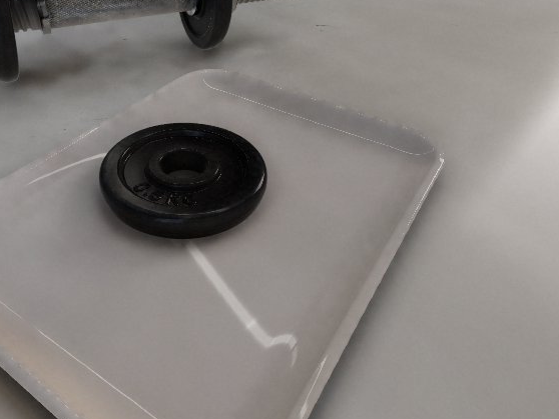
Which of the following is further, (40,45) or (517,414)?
(40,45)

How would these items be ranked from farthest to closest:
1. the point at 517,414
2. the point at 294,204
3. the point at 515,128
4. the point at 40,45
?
the point at 40,45 → the point at 515,128 → the point at 294,204 → the point at 517,414

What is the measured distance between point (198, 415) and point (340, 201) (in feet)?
0.468

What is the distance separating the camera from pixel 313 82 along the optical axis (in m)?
0.367

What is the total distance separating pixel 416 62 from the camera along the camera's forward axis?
0.420 m

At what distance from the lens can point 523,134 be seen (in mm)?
336

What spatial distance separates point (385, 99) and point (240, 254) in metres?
0.213

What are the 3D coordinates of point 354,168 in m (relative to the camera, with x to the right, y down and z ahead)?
(0.042, -0.024, 0.270)

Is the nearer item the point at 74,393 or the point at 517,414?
the point at 74,393

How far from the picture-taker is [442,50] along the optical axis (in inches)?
17.67

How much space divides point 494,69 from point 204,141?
302 mm

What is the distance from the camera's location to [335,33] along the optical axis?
1.510 feet

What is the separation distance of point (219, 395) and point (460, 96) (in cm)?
32.1

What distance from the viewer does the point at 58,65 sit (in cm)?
34.2

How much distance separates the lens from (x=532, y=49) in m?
0.472

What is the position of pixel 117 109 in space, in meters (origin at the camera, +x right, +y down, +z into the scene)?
(-0.124, -0.075, 0.298)

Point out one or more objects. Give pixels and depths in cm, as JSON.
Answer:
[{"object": "white tray", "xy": [38, 282], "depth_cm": 17.1}, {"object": "silver dumbbell bar", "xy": [143, 1], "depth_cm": 33.4}]

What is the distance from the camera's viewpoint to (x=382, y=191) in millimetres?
256
